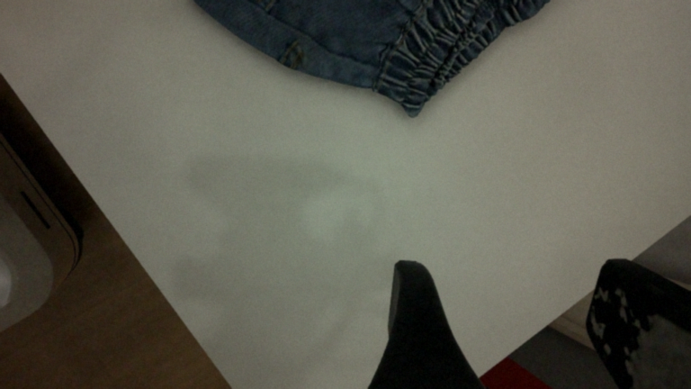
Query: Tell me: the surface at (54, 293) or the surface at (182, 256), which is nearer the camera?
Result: The surface at (182, 256)
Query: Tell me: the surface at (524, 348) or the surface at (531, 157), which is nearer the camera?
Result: The surface at (531, 157)
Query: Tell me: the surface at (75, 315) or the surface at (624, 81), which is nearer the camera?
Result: The surface at (624, 81)
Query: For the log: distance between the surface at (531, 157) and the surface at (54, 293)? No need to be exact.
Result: Approx. 38 inches
